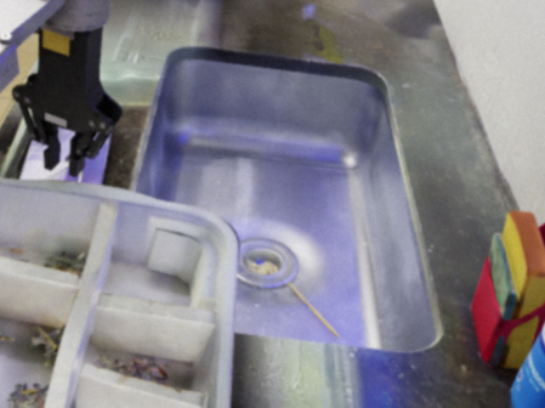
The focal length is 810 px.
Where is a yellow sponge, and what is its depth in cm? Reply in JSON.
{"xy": [526, 282], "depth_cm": 62.9}
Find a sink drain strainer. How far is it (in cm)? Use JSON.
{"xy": [278, 260], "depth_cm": 99.4}
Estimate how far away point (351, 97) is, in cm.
114.5
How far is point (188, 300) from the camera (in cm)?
70.0
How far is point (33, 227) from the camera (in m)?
0.711
